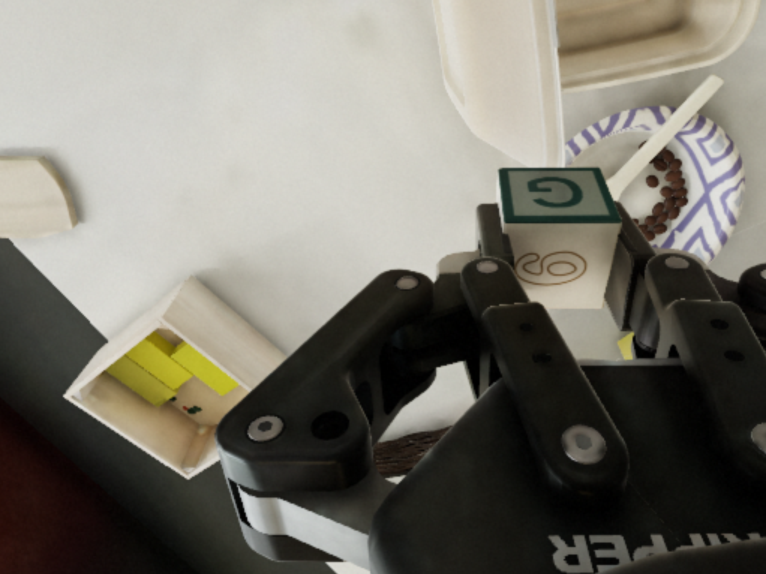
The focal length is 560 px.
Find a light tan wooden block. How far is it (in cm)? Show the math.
Location: (41, 203)
Opposite edges: (6, 156), (39, 238)
Span in pixels = √((39 − 6)² + (238 − 156)²) = 88 px
Actual span ≈ 6.7 cm
Depth = focal length × actual span ÷ span in pixels = 560 × 6.7 ÷ 88 = 42.6 cm
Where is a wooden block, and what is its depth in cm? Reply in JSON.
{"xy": [562, 227], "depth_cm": 14.4}
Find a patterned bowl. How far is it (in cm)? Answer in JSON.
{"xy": [709, 189], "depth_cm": 40.9}
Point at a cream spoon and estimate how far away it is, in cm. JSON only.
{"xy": [688, 113], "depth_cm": 35.6}
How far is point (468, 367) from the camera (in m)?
0.132
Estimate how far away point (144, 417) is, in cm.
51.8
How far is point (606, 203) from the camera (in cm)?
14.9
